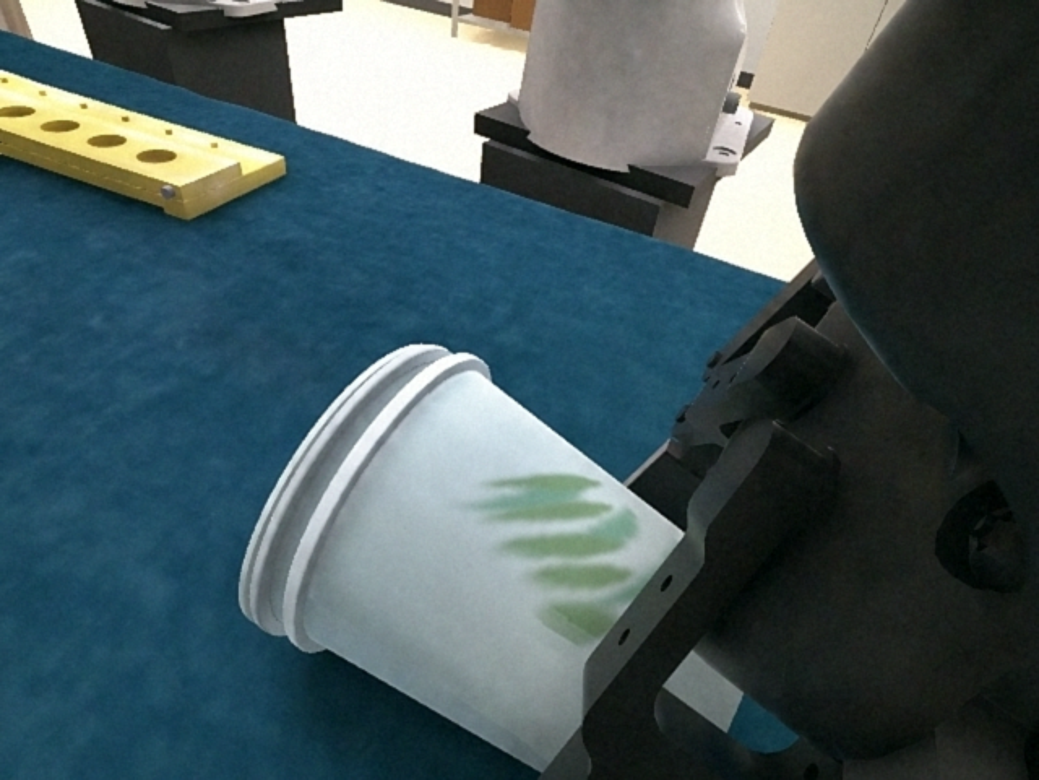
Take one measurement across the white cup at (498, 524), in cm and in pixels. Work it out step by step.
Physical size ~ 5.3 cm
Edges: (419, 669), (550, 429)
Size in pixels = sqrt((550 - 419)**2 + (669 - 429)**2) = 273 px
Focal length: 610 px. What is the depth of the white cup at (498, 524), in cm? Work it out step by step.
Depth = focal length * physical size / size in pixels = 610 * 5.3 / 273 = 11.8 cm
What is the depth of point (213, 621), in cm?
15.5
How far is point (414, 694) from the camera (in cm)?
12.0
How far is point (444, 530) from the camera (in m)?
0.11
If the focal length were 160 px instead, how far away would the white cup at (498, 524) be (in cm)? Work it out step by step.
Depth = focal length * physical size / size in pixels = 160 * 5.3 / 273 = 3.1 cm
